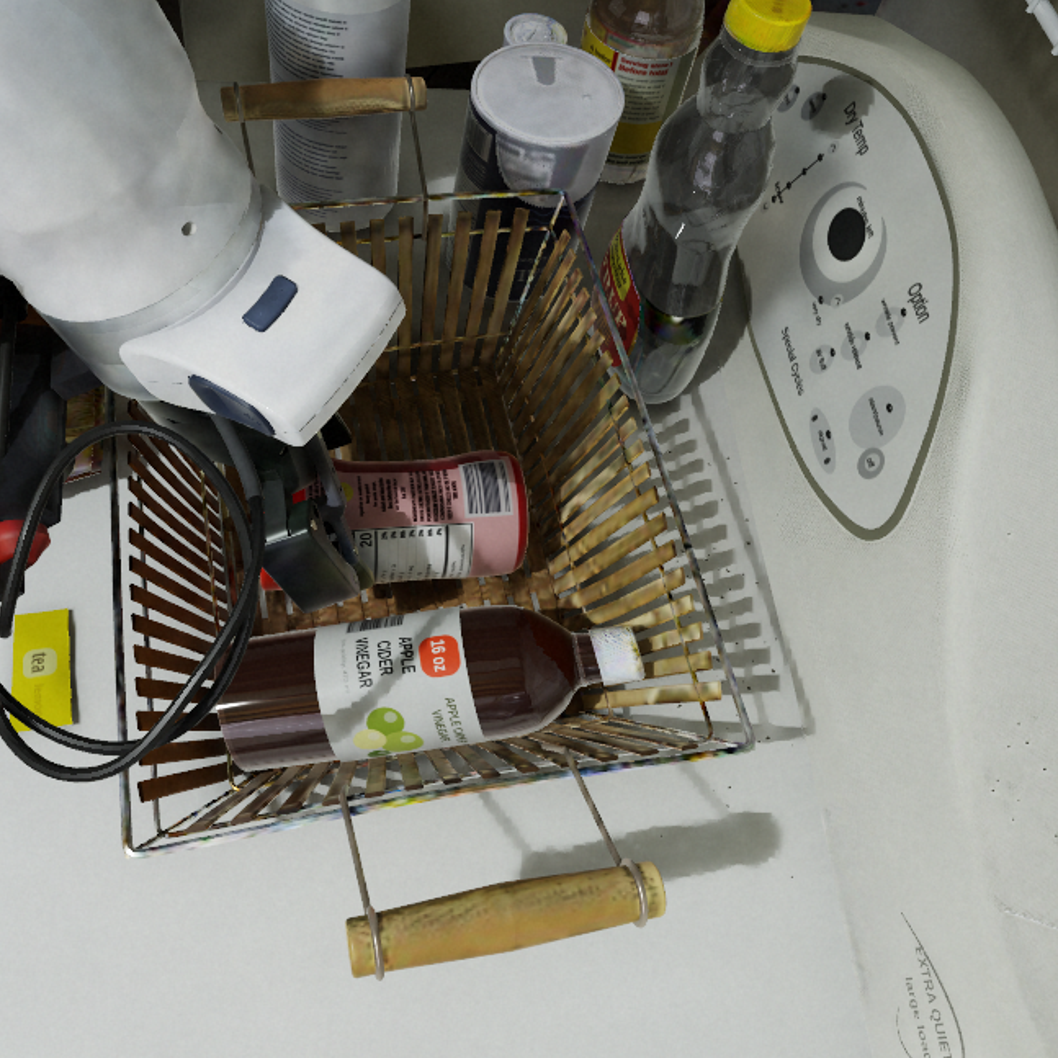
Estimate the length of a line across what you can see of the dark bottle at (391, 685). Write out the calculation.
True size ≈ 16.9 cm
Opposite edges: (217, 711), (594, 655)
Size in pixels = √((594 − 217)² + (711 − 655)²) = 381 px
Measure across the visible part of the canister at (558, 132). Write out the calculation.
True size ≈ 8.1 cm
Opposite edges: (467, 106), (609, 147)
Size in pixels = √((609 − 467)² + (147 − 106)²) = 148 px
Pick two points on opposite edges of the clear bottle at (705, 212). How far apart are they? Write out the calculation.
True size ≈ 5.7 cm
Opposite edges: (642, 189), (743, 227)
Size in pixels = √((743 − 642)² + (227 − 189)²) = 108 px
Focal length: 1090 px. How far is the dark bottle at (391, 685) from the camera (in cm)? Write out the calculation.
Distance = focal length × true size / size in pixels = 1090 × 16.9 / 381 = 48.3 cm
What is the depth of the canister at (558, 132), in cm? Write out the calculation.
Distance = focal length × true size / size in pixels = 1090 × 8.1 / 148 = 59.7 cm
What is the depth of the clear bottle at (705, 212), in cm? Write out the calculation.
Distance = focal length × true size / size in pixels = 1090 × 5.7 / 108 = 57.5 cm
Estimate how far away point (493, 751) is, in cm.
48.6
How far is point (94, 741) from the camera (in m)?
0.370
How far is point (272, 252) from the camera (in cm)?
36.4
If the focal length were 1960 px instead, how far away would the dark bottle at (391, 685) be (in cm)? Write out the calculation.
Distance = focal length × true size / size in pixels = 1960 × 16.9 / 381 = 86.9 cm
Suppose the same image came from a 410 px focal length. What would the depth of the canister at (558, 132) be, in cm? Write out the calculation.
Distance = focal length × true size / size in pixels = 410 × 8.1 / 148 = 22.4 cm
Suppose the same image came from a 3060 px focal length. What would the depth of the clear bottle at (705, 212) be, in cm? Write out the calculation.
Distance = focal length × true size / size in pixels = 3060 × 5.7 / 108 = 161.5 cm
